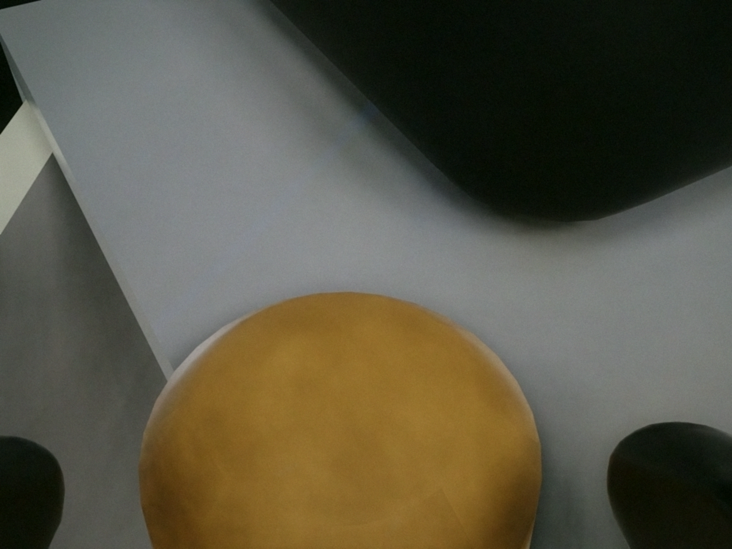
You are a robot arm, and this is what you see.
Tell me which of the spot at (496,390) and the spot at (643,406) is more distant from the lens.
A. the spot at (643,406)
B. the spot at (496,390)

A

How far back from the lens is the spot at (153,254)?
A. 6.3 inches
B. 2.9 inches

A

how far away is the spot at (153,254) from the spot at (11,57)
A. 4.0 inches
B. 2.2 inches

A

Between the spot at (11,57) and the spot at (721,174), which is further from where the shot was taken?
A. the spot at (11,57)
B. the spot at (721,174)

A

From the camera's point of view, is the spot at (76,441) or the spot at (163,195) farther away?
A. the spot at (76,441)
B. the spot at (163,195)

A

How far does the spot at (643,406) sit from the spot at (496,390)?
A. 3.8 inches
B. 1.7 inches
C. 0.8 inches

B

